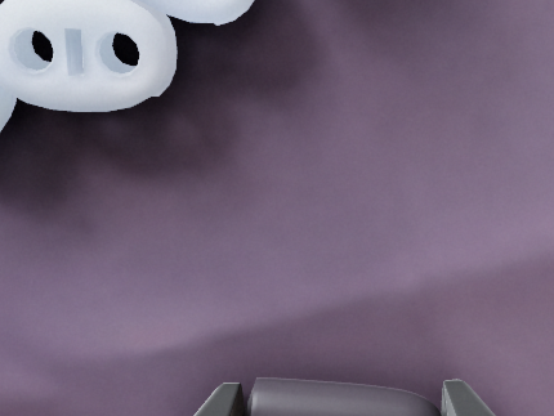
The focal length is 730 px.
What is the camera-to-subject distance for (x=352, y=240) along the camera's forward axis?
0.10m

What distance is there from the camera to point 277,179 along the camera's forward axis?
0.327 feet

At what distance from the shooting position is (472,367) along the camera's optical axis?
108 mm

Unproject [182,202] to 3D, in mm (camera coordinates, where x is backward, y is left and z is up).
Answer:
(-102, 13, 1)

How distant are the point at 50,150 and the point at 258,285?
0.03 m

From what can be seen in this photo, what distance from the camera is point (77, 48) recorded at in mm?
89

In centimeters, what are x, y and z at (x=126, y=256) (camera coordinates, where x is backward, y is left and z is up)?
(-10.5, 2.1, -0.7)

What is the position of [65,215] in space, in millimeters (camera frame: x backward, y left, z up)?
(-104, 29, -1)

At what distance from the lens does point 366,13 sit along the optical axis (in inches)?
3.57

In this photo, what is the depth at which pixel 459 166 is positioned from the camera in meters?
0.10

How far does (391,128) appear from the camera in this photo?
96 mm

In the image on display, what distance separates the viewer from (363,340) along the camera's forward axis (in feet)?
0.35

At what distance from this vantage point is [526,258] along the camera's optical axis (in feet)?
0.33
